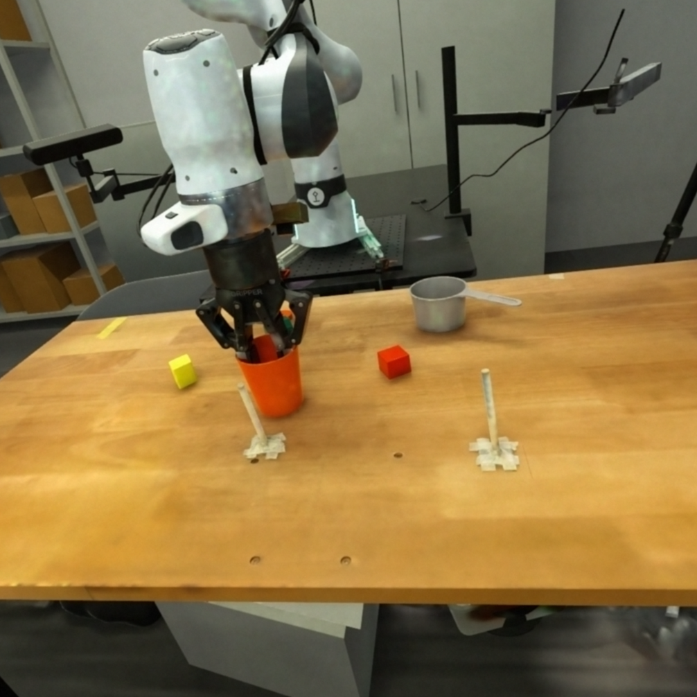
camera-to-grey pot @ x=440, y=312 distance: 71 centimetres.
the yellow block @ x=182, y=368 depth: 70 centimetres.
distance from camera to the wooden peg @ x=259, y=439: 58 centimetres.
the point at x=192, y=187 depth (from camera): 46 centimetres.
